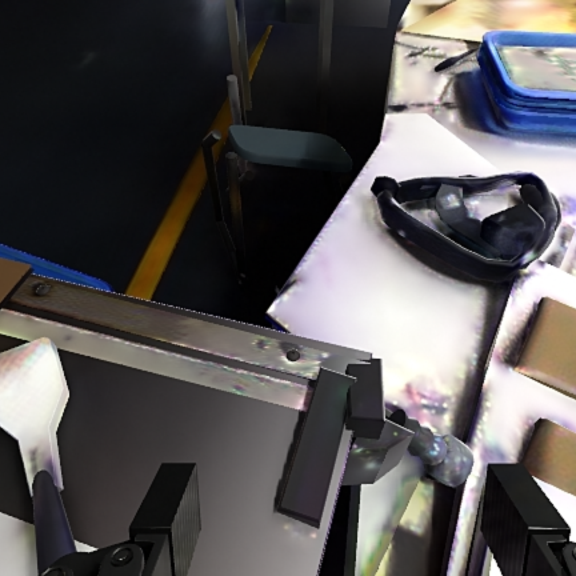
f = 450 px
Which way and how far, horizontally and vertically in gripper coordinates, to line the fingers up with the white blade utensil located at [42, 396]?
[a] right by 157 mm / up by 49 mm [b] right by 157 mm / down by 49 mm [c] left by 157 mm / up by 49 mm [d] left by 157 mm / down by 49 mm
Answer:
d
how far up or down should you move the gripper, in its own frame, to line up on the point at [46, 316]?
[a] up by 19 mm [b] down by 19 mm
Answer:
b
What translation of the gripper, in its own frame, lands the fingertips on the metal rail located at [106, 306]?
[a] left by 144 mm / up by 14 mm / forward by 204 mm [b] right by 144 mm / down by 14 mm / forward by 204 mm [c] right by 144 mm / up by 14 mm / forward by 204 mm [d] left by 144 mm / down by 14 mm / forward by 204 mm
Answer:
d
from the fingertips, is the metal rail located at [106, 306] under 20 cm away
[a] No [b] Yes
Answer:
a
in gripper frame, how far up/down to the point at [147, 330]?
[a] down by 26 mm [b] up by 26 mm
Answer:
a
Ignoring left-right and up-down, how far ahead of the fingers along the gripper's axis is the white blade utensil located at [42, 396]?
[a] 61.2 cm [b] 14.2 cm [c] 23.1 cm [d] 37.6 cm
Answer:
b
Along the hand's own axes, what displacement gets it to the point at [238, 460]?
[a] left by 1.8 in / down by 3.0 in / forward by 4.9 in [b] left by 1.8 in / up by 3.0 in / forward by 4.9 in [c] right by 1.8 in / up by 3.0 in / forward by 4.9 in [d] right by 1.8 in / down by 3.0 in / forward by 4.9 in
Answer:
a
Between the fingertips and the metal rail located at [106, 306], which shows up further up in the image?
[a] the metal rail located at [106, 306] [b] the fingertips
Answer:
a
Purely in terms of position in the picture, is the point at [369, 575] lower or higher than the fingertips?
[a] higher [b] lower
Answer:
b
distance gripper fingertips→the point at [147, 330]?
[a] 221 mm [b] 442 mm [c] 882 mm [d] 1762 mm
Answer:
a
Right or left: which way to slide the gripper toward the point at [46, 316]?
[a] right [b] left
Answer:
b
